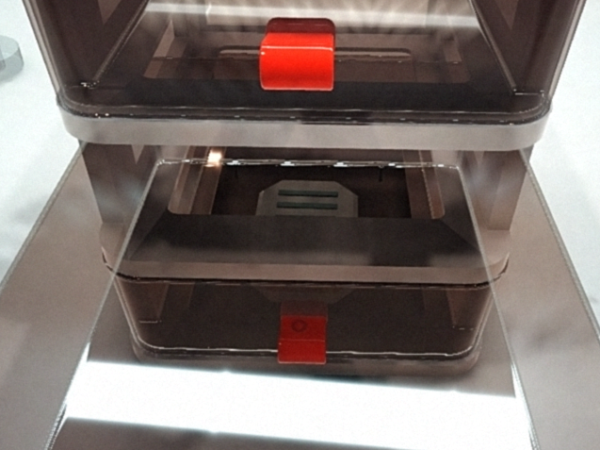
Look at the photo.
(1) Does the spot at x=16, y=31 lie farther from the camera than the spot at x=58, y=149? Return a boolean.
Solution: true
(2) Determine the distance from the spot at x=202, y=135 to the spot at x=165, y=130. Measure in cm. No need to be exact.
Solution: 1
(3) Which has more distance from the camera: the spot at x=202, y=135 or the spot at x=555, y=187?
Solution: spot at x=555, y=187
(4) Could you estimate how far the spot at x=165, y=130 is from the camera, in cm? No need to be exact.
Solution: 16
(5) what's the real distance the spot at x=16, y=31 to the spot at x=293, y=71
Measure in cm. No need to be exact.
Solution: 40
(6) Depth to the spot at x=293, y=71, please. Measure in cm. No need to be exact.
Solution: 13
